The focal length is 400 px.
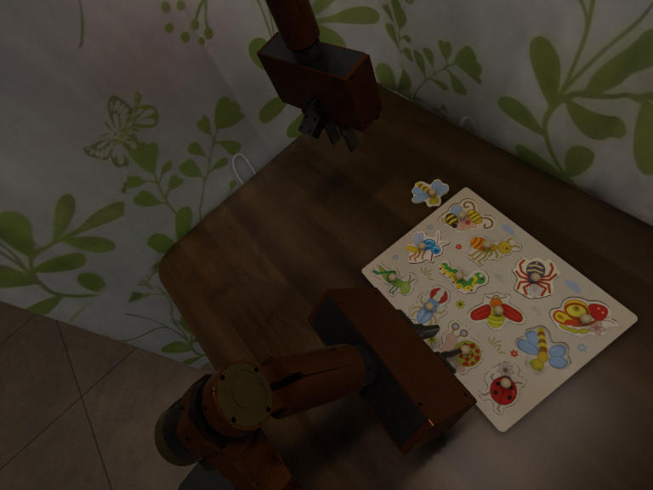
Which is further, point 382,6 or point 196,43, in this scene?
point 382,6

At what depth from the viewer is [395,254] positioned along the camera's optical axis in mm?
647

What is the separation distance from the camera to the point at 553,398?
0.492 meters

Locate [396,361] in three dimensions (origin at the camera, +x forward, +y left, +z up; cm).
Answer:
(36.2, -6.3, -10.4)

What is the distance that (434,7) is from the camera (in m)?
0.565

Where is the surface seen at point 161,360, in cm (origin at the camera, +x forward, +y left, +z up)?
(161.5, 66.1, -46.0)

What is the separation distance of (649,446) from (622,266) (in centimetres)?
21.7

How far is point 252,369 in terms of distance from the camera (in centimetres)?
28.3

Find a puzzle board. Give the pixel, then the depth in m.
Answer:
[542,361], 0.512 m

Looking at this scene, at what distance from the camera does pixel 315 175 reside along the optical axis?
0.796 metres

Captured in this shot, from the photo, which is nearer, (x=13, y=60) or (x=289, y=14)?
(x=289, y=14)

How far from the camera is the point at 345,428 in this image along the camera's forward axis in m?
0.555

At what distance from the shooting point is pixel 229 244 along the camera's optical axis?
30.84 inches

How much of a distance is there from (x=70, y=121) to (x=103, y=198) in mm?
141

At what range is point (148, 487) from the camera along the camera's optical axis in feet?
4.542

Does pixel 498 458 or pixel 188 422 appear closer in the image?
pixel 188 422

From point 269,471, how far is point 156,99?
58.4cm

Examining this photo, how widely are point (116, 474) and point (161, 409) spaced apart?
0.833 feet
